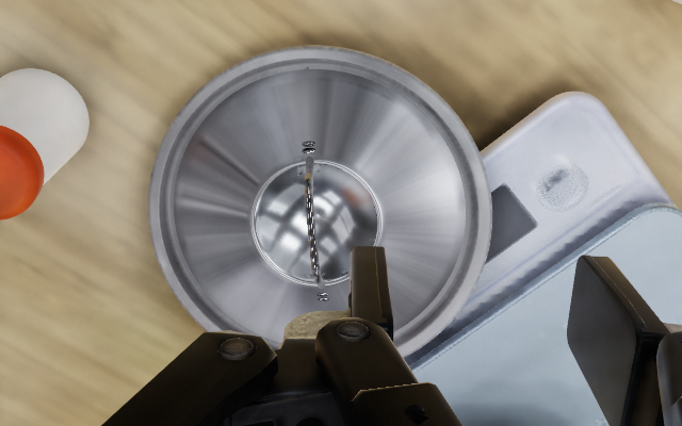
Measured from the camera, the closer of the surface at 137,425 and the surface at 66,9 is the surface at 137,425.
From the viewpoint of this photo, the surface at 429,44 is 0.262 m away.
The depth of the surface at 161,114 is 0.266 m.
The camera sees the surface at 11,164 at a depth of 0.213 m.
